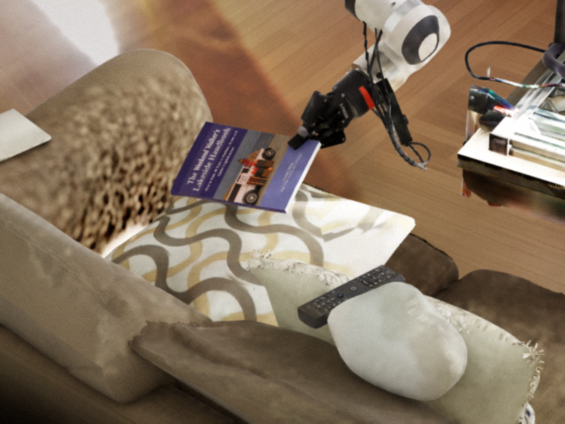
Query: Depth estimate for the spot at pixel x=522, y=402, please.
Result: 2.45 m
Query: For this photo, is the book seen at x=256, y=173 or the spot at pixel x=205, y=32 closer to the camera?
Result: The book seen at x=256, y=173
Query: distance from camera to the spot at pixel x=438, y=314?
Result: 2.38 m
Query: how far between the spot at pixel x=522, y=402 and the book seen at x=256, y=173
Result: 0.72 m
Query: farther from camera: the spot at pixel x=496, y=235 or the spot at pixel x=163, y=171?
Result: The spot at pixel x=496, y=235
